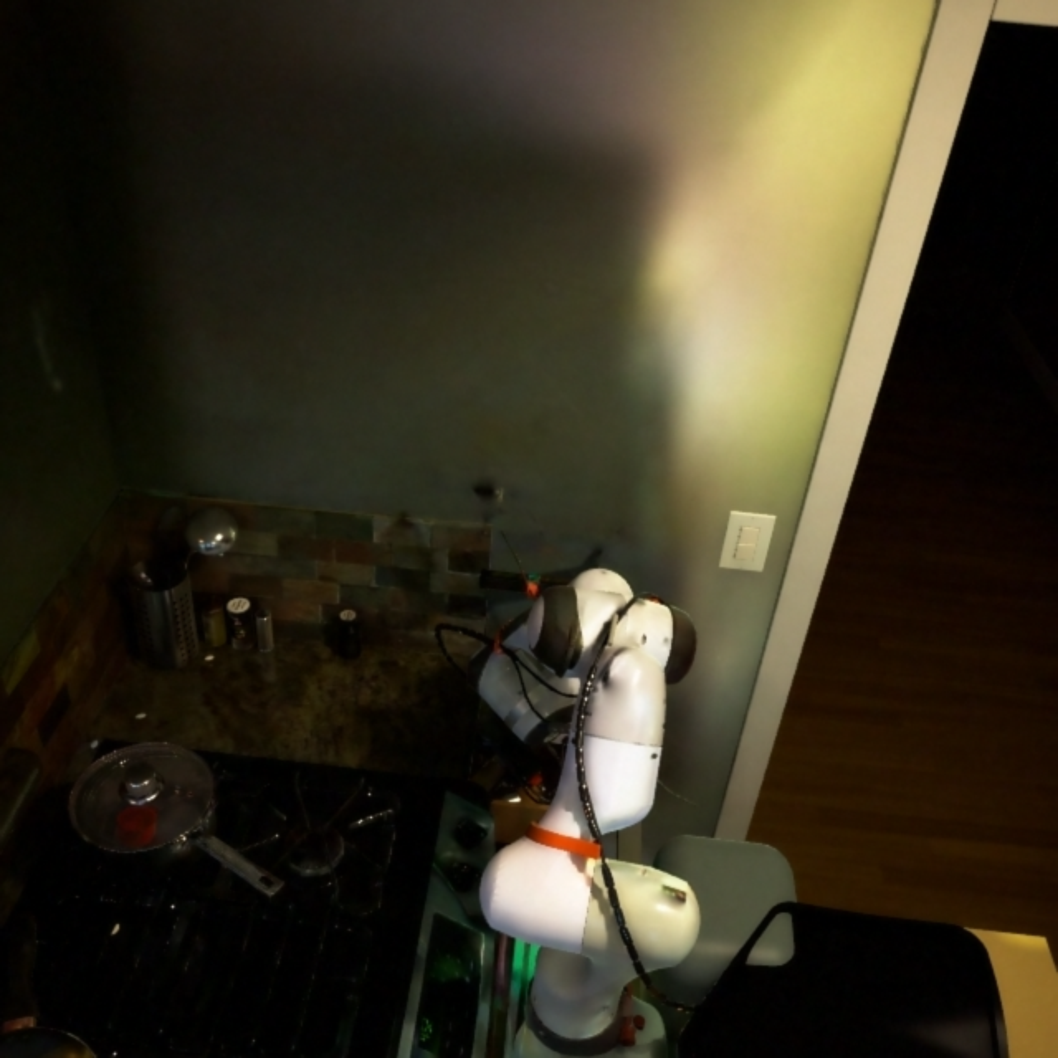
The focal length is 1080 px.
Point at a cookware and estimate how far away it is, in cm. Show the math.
Position in the image: (111, 812)
Edge pixels: (69, 797), (214, 797)
Span in pixels = 214 - 69 = 145 px
Real span ≈ 19.3 cm
Depth = focal length * real span / span in pixels = 1080 * 19.3 / 145 = 143.8 cm
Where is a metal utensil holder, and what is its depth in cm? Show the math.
Position in the image: (167, 612)
Edge pixels: (154, 557), (173, 669)
Span in pixels = sqrt((173 - 154)^2 + (669 - 557)^2) = 114 px
Real span ≈ 20.1 cm
Depth = focal length * real span / span in pixels = 1080 * 20.1 / 114 = 190.4 cm
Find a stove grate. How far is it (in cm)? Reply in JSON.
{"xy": [392, 822], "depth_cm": 163.5}
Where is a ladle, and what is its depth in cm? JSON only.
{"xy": [217, 538], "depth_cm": 178.2}
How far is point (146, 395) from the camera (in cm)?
174.1
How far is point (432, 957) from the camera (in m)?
1.51
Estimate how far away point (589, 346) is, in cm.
163.2
